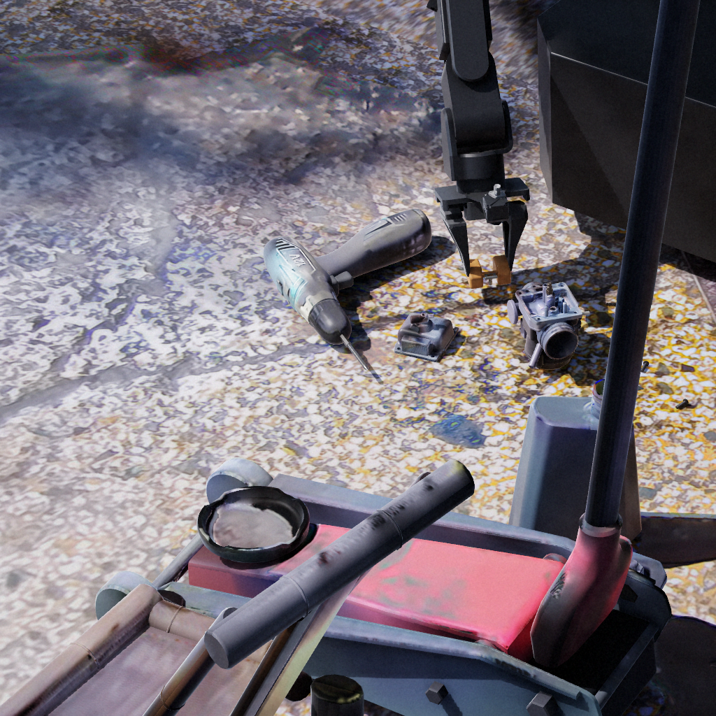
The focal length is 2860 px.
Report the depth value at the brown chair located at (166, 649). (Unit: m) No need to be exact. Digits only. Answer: 2.6
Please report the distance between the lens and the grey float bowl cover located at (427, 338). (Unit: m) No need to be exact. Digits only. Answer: 3.3
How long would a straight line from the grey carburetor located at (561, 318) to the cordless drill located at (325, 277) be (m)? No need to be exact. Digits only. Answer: 0.3
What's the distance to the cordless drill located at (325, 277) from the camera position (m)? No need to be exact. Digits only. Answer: 3.3
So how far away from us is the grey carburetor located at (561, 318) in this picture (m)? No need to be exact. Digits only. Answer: 3.2
